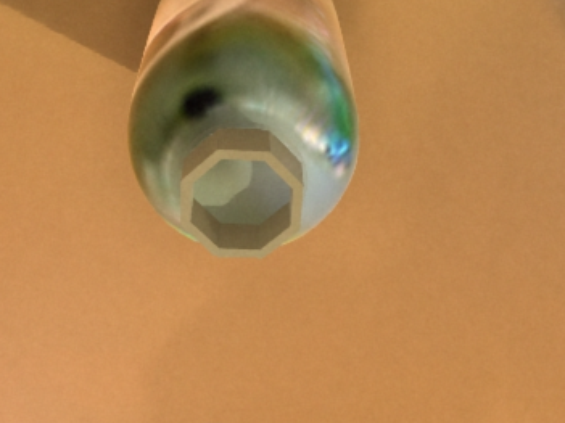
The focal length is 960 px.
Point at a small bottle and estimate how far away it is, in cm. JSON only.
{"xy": [247, 143], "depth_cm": 13.1}
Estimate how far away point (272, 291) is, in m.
0.230
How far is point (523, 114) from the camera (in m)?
0.205
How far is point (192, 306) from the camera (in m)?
0.232
